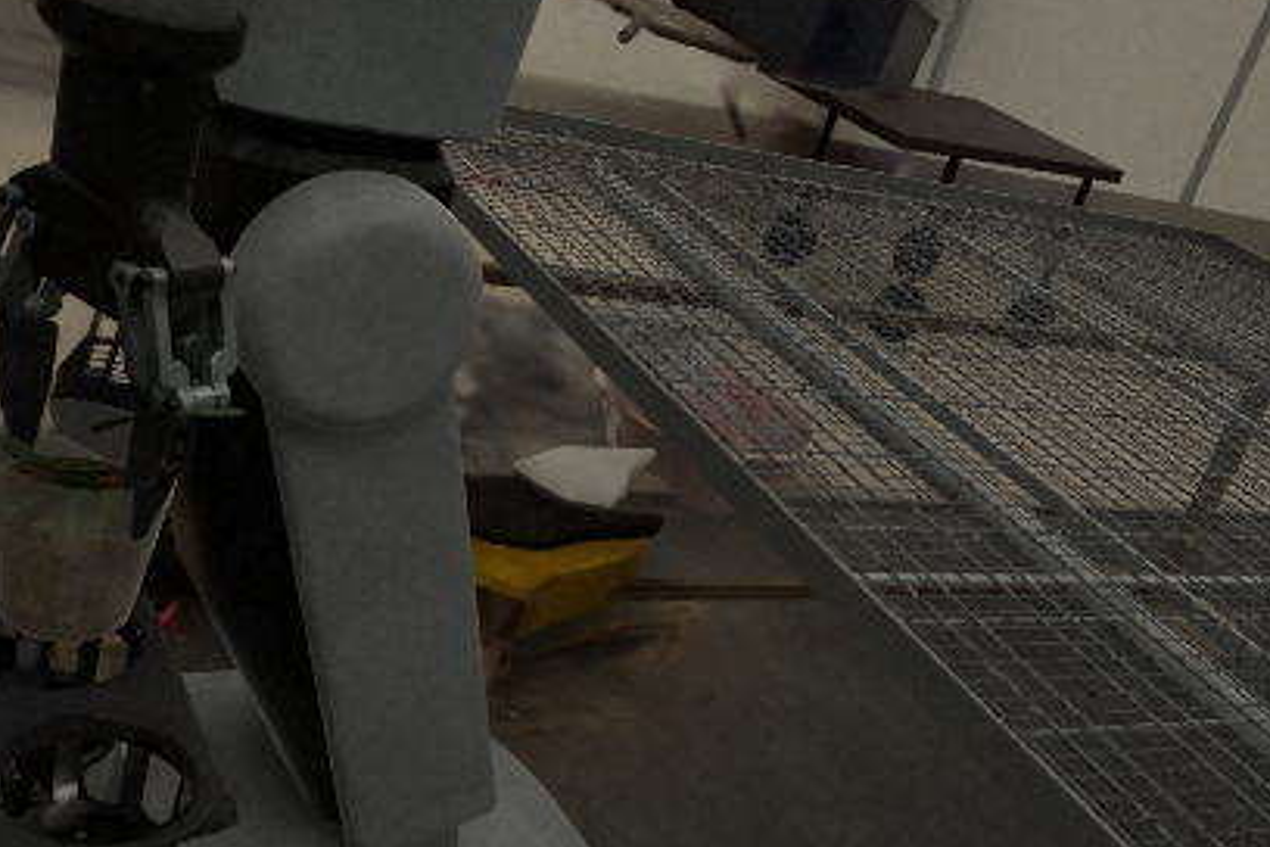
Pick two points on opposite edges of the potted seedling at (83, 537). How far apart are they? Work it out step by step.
Actual size ≈ 10.0 cm
Endpoints: (71, 398), (93, 640)
Size in pixels = √((93 - 71)² + (640 - 398)²) = 243 px
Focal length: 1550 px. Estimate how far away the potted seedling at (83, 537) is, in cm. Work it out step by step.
Depth = focal length × actual size / size in pixels = 1550 × 10.0 / 243 = 63.8 cm
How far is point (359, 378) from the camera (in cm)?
84.2
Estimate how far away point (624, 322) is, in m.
1.53
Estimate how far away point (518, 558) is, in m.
2.00
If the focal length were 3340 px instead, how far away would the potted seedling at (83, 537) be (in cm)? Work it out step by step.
Depth = focal length × actual size / size in pixels = 3340 × 10.0 / 243 = 137.4 cm
